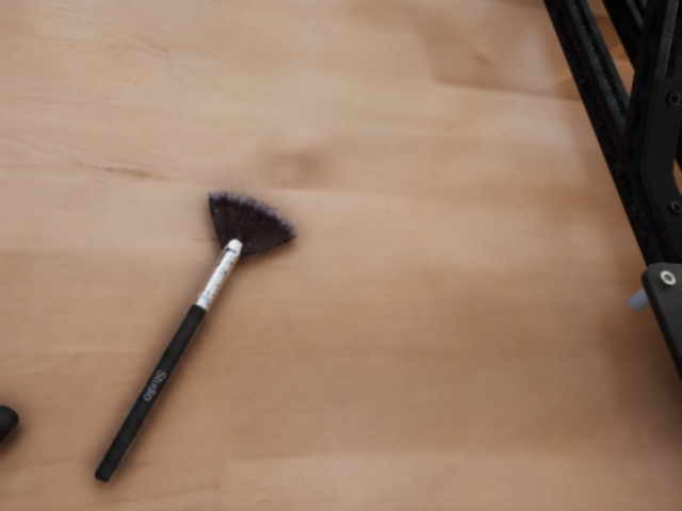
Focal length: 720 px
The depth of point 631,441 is 0.348 meters.
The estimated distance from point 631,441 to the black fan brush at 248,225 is 0.213 meters.
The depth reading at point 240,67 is 0.418 meters.
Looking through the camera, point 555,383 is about 0.355 meters away.
